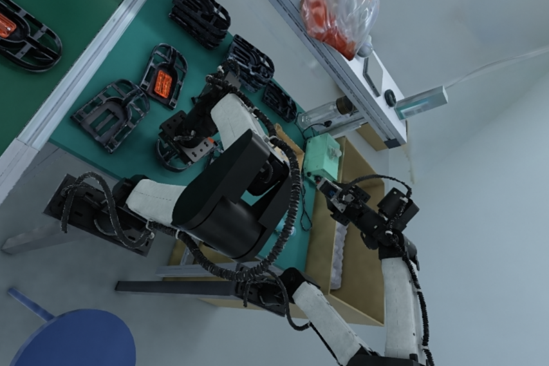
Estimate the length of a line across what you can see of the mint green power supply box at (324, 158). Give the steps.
Physical span ≈ 12.3 cm
Endpoints: (304, 157), (338, 160)
Span in pixels = √((338 − 304)² + (160 − 157)²) = 34 px
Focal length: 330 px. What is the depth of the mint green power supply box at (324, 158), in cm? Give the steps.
Distance from the camera = focal length × physical span ÷ span in pixels = 330 × 12.3 ÷ 34 = 119.4 cm
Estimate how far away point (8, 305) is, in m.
1.161
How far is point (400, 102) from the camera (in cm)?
102.5
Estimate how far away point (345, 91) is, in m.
0.910
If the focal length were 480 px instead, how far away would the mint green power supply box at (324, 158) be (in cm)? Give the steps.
Distance from the camera = focal length × physical span ÷ span in pixels = 480 × 12.3 ÷ 34 = 173.6 cm
